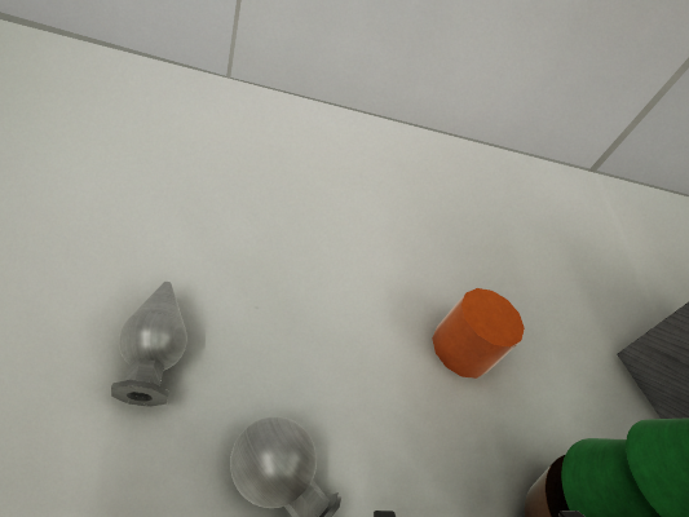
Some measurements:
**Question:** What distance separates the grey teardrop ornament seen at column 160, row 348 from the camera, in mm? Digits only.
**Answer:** 259

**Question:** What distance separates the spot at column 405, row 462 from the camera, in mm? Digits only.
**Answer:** 296

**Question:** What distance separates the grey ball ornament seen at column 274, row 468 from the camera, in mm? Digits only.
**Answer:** 232

